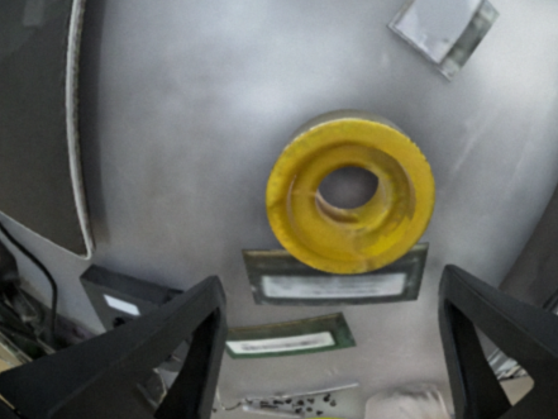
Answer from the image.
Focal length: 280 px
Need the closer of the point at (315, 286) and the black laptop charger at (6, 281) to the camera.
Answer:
point at (315, 286)
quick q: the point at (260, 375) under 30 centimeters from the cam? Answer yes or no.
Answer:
yes
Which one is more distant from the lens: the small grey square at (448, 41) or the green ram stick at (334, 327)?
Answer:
green ram stick
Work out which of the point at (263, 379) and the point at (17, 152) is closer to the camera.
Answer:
point at (17, 152)
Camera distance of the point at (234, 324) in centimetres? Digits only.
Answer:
12.8
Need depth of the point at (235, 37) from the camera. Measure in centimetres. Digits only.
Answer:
6.8
